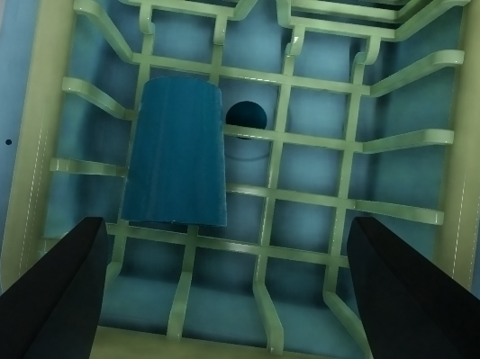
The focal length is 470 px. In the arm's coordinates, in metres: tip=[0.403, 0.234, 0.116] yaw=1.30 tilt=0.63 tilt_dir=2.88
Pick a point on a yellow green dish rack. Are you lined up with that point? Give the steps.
Yellow green dish rack: at (458, 223)
Where the gripper would land if lowered straight down: (220, 216)
Offset right in the image ≈ 0.069 m
Offset up in the image ≈ 0.001 m
Image right, in the arm's axes = (cos(yaw), sin(yaw)) = (cos(1.30), sin(1.30)) = (0.267, 0.964)
Image up, in the arm's axes = (-sin(yaw), cos(yaw)) = (-0.964, 0.267)
Move = offset right × image right + offset up × image up = 0.069 × (0.267, 0.964) + 0.001 × (-0.964, 0.267) = (0.017, 0.067) m
New position = tip + move = (0.403, 0.234) + (0.017, 0.067) = (0.420, 0.301) m
Distance to move = √(0.017² + 0.067²) = 0.069 m
Lined up (within 0.02 m)? 0.069 ≥ 0.02, so no
